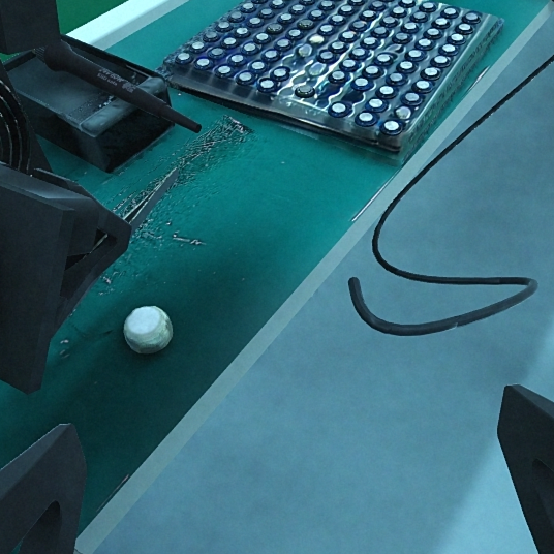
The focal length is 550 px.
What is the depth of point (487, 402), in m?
1.046
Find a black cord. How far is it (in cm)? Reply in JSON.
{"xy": [357, 287], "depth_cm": 24.5}
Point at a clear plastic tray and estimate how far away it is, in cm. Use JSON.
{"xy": [312, 123], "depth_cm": 40.1}
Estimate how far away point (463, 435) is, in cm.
100.6
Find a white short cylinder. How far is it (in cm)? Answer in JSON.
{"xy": [142, 334], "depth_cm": 28.4}
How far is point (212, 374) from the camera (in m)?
0.282
